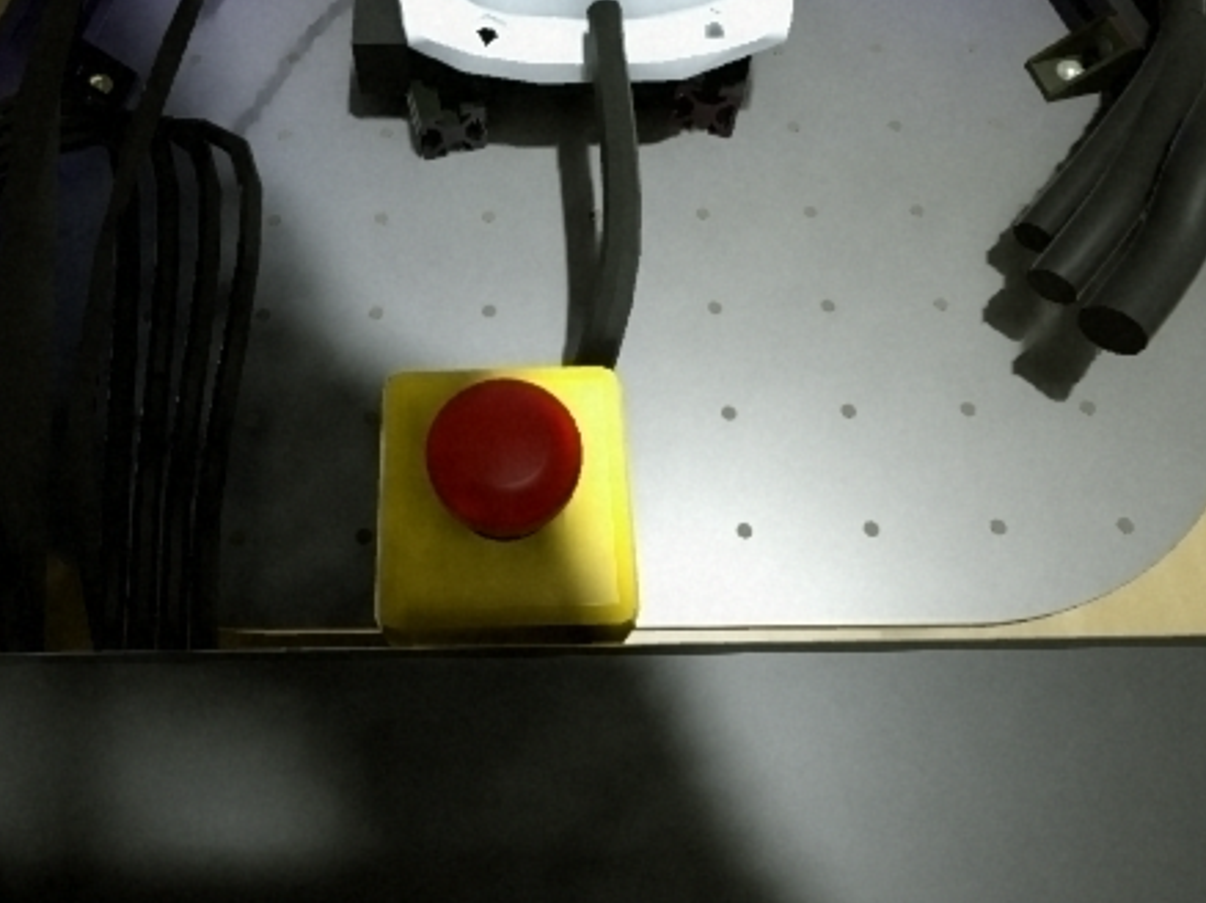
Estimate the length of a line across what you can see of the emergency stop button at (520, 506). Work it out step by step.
Actual size ≈ 6.6 cm
Endpoints: (379, 509), (630, 504)
Size in pixels = sqrt((630 - 379)^2 + (509 - 504)^2) = 251 px
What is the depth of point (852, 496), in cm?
31.6
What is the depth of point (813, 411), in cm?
33.0
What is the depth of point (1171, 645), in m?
0.219
